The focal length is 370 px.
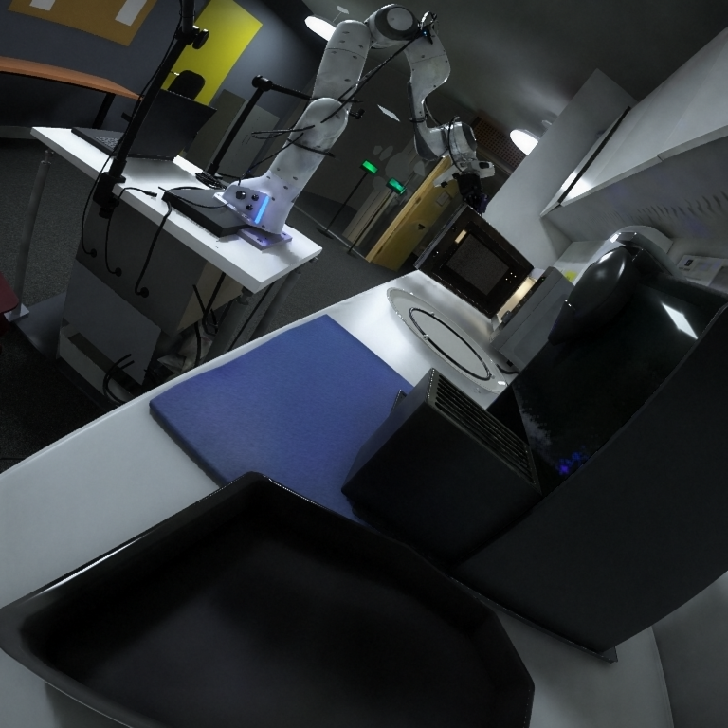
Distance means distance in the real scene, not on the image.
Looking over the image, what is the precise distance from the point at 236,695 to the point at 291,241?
114.3 centimetres

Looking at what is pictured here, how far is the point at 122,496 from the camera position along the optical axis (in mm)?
128

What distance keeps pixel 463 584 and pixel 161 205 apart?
898 mm

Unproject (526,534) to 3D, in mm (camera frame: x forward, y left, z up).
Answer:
(181, -92, -97)

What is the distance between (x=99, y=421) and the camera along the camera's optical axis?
0.145 metres

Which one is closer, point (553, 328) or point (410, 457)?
point (410, 457)

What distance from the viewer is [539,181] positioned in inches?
78.33

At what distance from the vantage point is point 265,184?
86.0cm

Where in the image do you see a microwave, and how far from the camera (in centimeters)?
(497, 283), 114.5 centimeters

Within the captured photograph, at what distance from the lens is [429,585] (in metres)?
0.138

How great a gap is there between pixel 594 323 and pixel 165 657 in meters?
0.296

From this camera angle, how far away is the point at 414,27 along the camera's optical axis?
643mm

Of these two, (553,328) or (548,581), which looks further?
(553,328)

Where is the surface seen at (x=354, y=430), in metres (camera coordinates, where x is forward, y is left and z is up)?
(0.264, 0.007, -0.048)

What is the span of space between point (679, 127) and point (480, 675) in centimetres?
99.6

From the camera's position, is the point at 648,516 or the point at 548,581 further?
the point at 548,581

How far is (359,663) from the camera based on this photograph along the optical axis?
0.318ft

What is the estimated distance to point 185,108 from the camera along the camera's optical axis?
82.5cm
